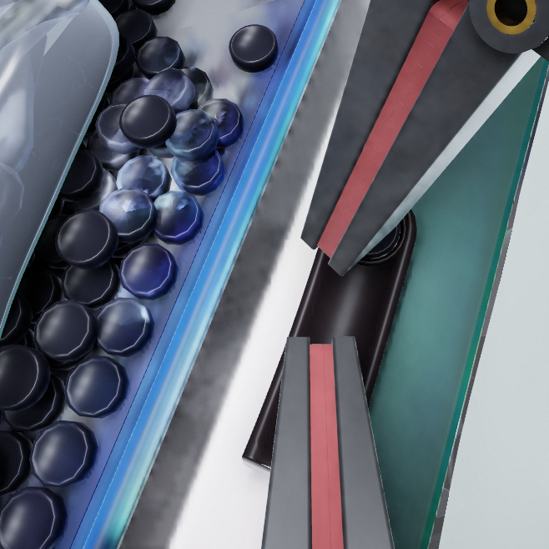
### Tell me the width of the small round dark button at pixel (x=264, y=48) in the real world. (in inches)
0.6 inches

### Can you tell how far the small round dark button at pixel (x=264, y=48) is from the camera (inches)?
7.4 inches

